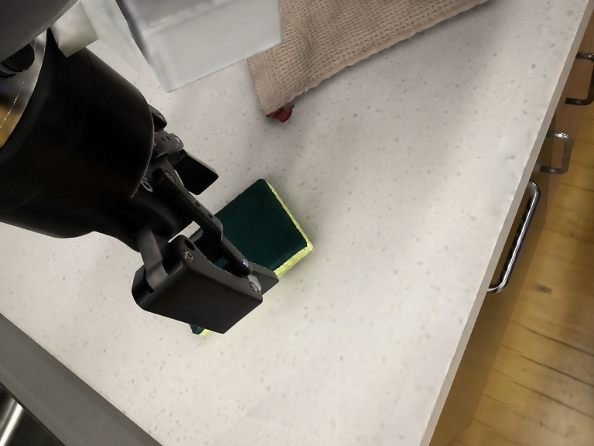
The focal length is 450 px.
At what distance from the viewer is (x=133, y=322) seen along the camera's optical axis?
15.19 inches

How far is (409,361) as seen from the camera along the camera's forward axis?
279mm

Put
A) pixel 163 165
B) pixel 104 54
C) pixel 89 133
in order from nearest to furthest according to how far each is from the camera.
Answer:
pixel 89 133, pixel 163 165, pixel 104 54

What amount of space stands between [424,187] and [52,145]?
9.13 inches

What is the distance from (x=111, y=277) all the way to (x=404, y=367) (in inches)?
10.75

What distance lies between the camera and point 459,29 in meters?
0.334

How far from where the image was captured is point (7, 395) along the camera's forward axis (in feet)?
1.871

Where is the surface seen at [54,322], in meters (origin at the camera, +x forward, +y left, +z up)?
(0.429, 0.229, -0.094)

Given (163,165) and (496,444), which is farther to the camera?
(496,444)

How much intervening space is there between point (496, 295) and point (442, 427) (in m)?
0.190

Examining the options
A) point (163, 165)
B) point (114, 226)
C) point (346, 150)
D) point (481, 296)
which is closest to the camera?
point (114, 226)

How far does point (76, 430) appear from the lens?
0.371 meters

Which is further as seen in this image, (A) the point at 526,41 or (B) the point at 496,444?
(B) the point at 496,444

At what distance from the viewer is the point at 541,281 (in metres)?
1.015

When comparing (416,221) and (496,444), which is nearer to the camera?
(416,221)

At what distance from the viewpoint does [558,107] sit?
565 millimetres

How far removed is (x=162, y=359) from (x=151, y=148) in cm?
23.1

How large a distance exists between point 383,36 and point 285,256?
0.191 metres

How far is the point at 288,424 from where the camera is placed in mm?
300

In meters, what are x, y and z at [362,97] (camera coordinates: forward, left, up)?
(0.354, -0.051, 0.098)

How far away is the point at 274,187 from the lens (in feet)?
1.195

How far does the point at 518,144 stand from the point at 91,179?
0.828 feet

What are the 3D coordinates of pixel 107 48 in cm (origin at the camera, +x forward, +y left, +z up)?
(53.1, 22.1, 20.4)
